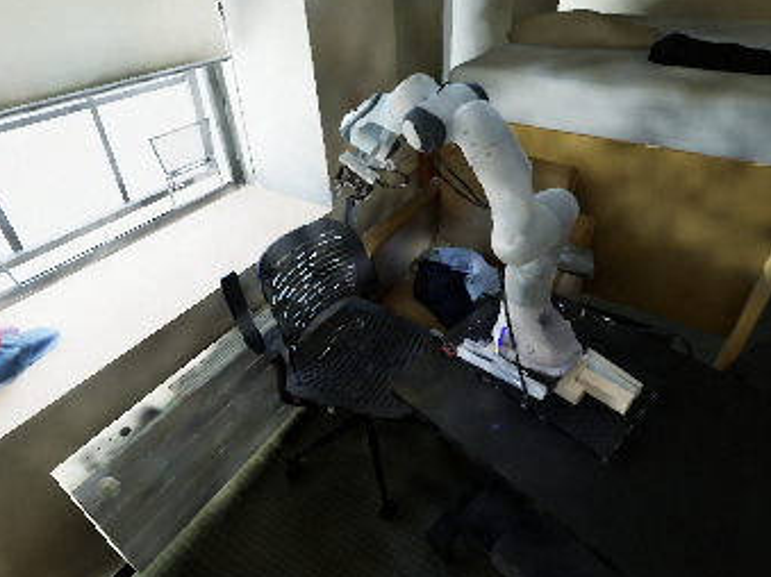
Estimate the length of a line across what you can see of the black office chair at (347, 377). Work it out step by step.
Real size ~ 105.0 cm
Edge pixels: (297, 227), (395, 517)
Apparent size = sqrt((395 - 297)**2 + (517 - 227)**2) = 306 px
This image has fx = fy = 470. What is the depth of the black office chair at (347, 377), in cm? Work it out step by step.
Distance = focal length * real size / apparent size = 470 * 105.0 / 306 = 161.3 cm
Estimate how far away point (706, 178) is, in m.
1.73
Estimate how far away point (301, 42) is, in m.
1.58
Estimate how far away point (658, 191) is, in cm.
184.2
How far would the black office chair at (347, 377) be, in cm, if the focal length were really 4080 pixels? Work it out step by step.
Distance = focal length * real size / apparent size = 4080 * 105.0 / 306 = 1400.0 cm
